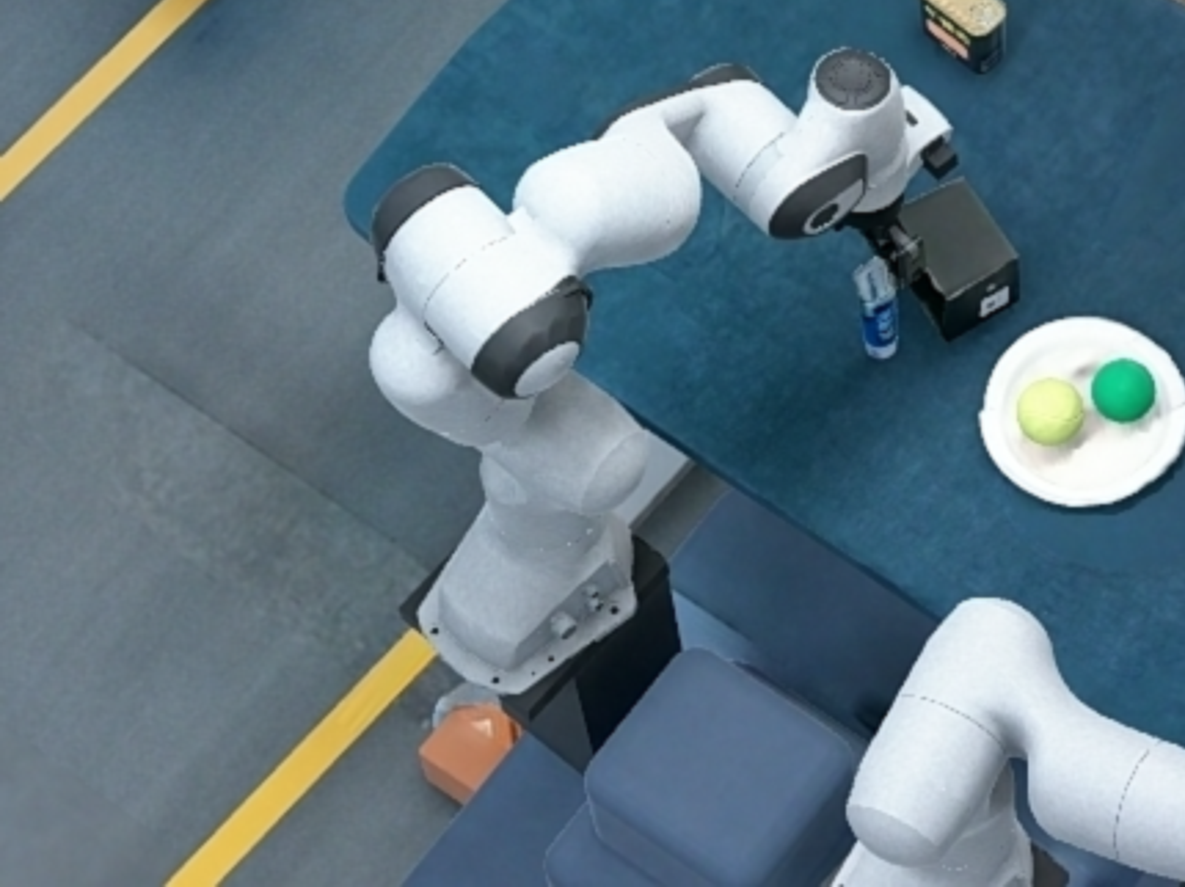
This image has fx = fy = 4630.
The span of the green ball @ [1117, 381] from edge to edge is 0.06 m.
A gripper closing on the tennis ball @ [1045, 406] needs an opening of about 0.07 m.
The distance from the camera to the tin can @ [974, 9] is 4.67 m.
